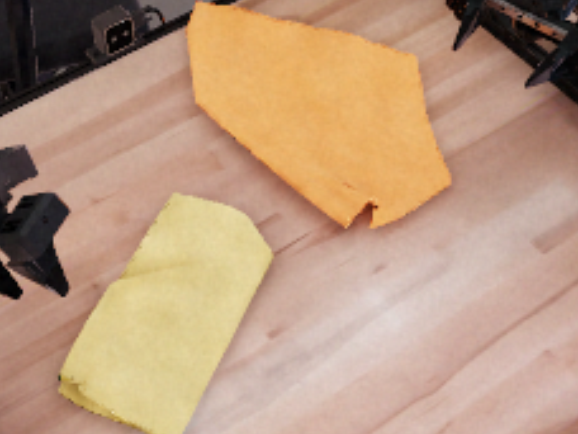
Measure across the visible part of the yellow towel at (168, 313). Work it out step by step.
Real size: about 14.1 cm
Endpoints: (112, 284), (227, 344)
Apparent size = sqrt((227 - 112)^2 + (344 - 284)^2) = 130 px
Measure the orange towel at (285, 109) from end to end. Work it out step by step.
Real size: about 32.5 cm
Endpoints: (193, 78), (445, 163)
Apparent size = sqrt((445 - 193)^2 + (163 - 78)^2) = 266 px
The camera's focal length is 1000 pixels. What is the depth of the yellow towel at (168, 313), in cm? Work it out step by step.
Distance = focal length * real size / apparent size = 1000 * 14.1 / 130 = 108.5 cm
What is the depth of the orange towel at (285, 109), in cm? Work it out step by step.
Distance = focal length * real size / apparent size = 1000 * 32.5 / 266 = 122.2 cm
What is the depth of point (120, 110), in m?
1.24
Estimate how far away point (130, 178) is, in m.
1.18
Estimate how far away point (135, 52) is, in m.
1.30
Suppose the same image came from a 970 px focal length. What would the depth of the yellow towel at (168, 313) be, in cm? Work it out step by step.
Distance = focal length * real size / apparent size = 970 * 14.1 / 130 = 105.2 cm
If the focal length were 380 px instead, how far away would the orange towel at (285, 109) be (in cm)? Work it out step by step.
Distance = focal length * real size / apparent size = 380 * 32.5 / 266 = 46.4 cm
